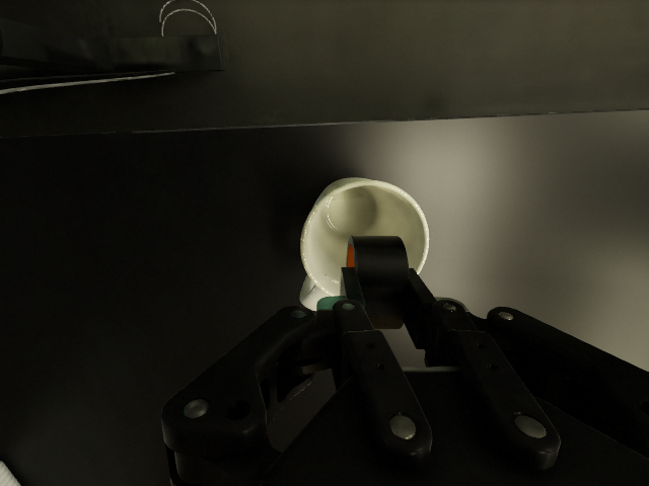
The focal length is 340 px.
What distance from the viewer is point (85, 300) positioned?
34.3 centimetres

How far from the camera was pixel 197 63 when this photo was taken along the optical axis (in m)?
0.84

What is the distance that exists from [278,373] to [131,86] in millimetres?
1075

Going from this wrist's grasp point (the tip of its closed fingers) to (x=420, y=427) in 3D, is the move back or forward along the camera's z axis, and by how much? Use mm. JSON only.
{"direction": "back", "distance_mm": 102}

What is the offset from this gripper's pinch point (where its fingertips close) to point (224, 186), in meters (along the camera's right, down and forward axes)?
(-0.116, -0.073, 0.139)

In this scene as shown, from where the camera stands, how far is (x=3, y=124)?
963 mm

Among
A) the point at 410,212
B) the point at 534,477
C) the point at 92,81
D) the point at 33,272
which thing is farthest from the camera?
the point at 92,81

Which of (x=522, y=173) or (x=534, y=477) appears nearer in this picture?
(x=534, y=477)

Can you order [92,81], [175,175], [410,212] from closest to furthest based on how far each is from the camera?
[410,212], [175,175], [92,81]

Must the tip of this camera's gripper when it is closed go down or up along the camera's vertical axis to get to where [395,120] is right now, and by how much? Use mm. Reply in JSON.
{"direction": "up", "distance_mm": 127}

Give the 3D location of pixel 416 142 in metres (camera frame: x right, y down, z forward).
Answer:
(0.081, -0.089, 0.304)

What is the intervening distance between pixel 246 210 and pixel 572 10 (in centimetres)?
110.7

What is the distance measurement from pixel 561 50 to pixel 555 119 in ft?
2.90

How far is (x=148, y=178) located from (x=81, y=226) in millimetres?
81

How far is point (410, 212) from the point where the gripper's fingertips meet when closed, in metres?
0.07

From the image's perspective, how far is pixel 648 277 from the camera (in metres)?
0.35

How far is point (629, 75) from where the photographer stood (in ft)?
3.17

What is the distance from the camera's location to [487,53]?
939 mm

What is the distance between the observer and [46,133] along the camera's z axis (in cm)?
97.3

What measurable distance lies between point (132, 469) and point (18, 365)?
178mm

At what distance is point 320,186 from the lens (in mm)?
314

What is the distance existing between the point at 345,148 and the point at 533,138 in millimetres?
168

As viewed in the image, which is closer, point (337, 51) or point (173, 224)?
point (173, 224)

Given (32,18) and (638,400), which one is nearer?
(638,400)

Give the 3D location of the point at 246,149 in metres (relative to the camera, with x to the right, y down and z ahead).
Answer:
(-0.068, -0.082, 0.302)

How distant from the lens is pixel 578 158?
1.028 feet

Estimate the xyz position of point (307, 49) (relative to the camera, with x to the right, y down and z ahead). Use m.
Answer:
(-0.045, -0.521, 0.925)
